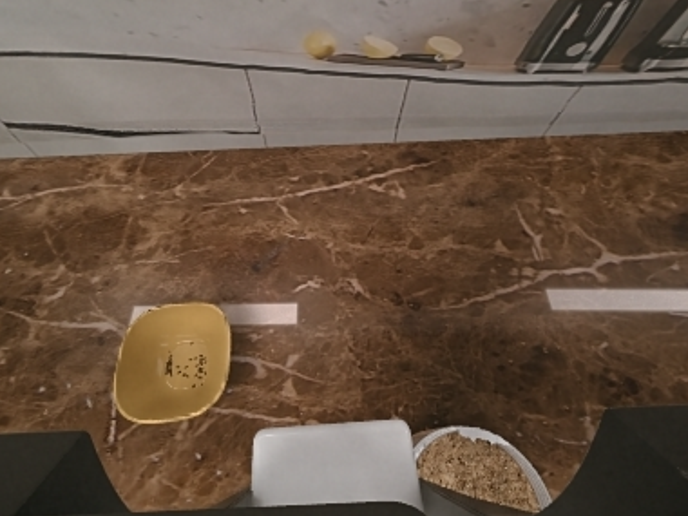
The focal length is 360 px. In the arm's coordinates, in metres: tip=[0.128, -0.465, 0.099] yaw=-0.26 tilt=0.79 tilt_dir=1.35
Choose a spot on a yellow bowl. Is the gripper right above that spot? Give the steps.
Yellow bowl: pixel (194, 344)
Spot straight below the gripper: (337, 467)
Error right in the picture: about -0.128 m
Error up in the picture: about 0.099 m
Picture right, in the arm's axes = (cos(yaw), sin(yaw)) = (cos(-0.26), sin(-0.26)) = (0.966, -0.257)
Picture up, in the arm's axes = (-sin(yaw), cos(yaw)) = (0.257, 0.966)
Move = error right * picture right + error up * picture up = -0.128 * (0.966, -0.257) + 0.099 * (0.257, 0.966) = (-0.098, 0.129) m
New position = tip + move = (0.128, -0.465) + (-0.098, 0.129) = (0.030, -0.336) m
Distance to move = sqrt((-0.098)^2 + 0.129^2) = 0.162 m
Lined up (within 0.02 m)? 0.162 >= 0.02, so no
